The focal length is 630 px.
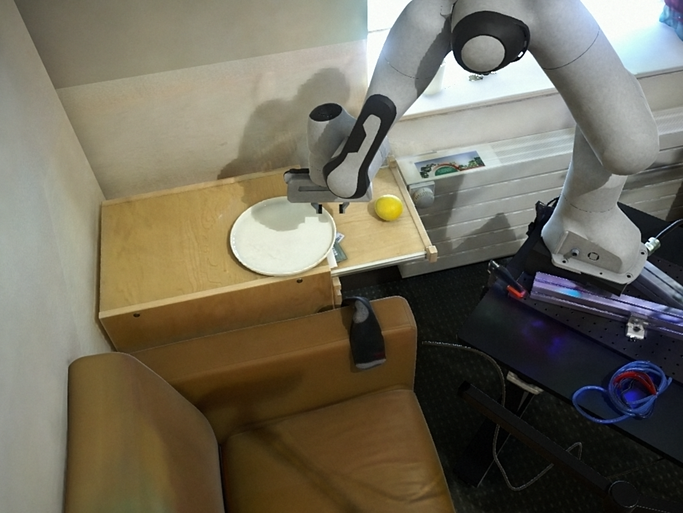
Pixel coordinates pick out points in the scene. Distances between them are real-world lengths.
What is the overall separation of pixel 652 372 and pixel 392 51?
827mm

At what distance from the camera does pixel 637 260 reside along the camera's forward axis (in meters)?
1.363

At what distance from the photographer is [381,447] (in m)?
1.514

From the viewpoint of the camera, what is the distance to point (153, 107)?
165.9 centimetres

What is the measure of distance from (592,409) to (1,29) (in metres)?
1.407

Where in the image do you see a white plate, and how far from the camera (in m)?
(261, 240), 1.599 m

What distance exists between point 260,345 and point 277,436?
0.881 ft

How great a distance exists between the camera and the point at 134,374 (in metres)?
1.240

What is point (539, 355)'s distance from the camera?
1.349m

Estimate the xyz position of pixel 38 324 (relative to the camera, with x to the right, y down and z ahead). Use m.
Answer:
(-0.549, 0.124, 1.147)

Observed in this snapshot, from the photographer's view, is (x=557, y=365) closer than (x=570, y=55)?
No

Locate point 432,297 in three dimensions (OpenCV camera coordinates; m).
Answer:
(0.343, 0.154, 2.382)

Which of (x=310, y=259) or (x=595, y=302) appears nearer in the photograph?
(x=595, y=302)

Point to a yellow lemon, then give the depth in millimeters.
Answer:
(391, 210), 1644 millimeters

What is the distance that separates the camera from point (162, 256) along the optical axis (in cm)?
158.6

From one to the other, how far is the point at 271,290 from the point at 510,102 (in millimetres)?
957

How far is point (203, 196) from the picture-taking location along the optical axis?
5.657 feet

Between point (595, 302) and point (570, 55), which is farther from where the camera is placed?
point (595, 302)

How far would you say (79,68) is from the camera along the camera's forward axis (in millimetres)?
1536
